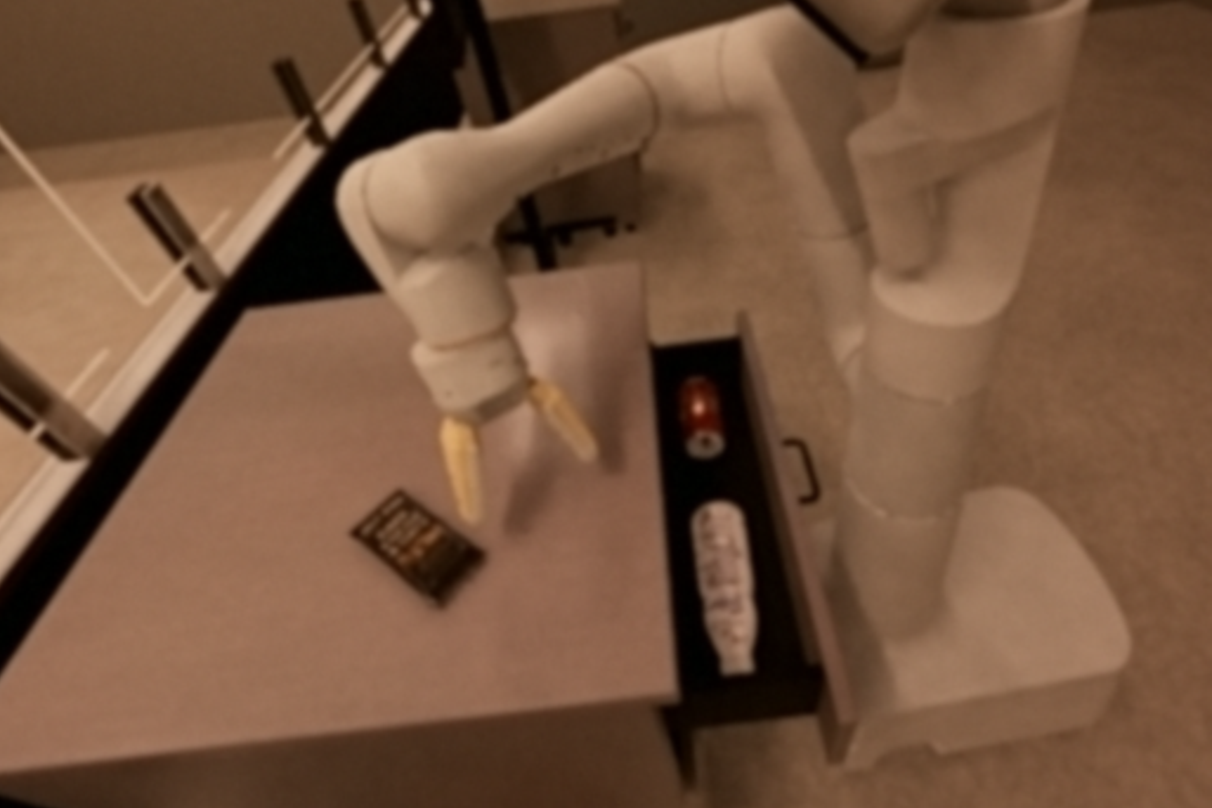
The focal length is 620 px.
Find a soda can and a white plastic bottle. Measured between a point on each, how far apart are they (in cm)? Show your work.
Soda can: pixel (709, 442), depth ≈ 89.8 cm
White plastic bottle: pixel (731, 589), depth ≈ 71.2 cm
Difference across the image ≈ 13.7 cm
Depth difference = 89.8 - 71.2 = 18.6 cm
Distance = sqrt(difference across the image^2 + depth difference^2) = sqrt(13.7^2 + 18.6^2) = 23.1 cm
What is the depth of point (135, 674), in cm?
52.7
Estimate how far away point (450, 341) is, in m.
0.464
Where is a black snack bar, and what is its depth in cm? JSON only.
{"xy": [395, 544], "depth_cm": 57.8}
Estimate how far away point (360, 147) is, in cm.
174.6
